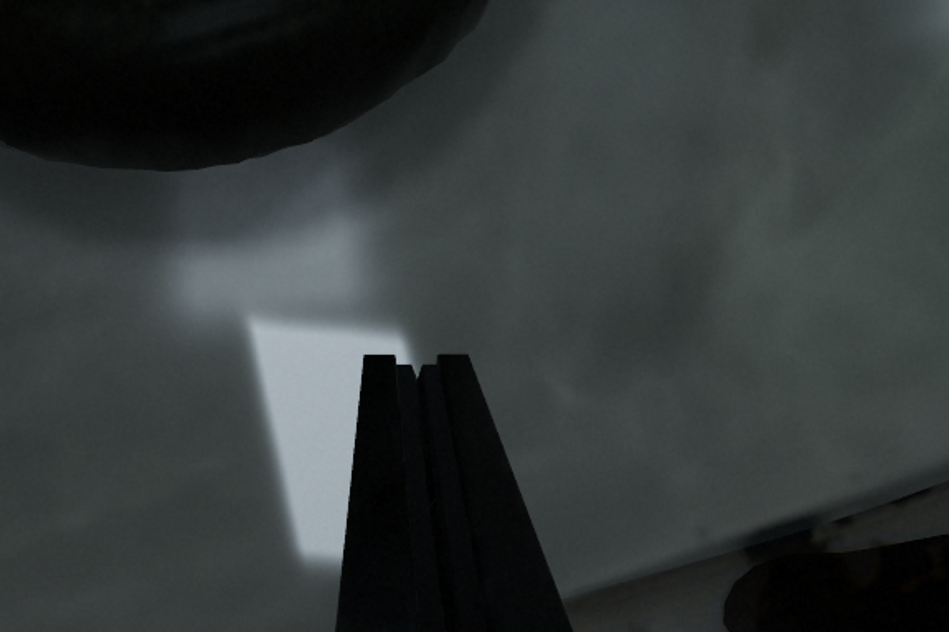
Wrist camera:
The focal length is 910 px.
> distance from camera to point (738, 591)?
8.5 inches
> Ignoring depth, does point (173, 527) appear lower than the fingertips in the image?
yes
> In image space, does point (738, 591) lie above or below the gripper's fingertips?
below
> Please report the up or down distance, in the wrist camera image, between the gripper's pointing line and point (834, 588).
3.4 inches down
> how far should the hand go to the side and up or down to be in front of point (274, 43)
0.9 inches left, 1.7 inches up
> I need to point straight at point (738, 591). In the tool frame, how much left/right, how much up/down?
3.3 inches right, 3.4 inches down
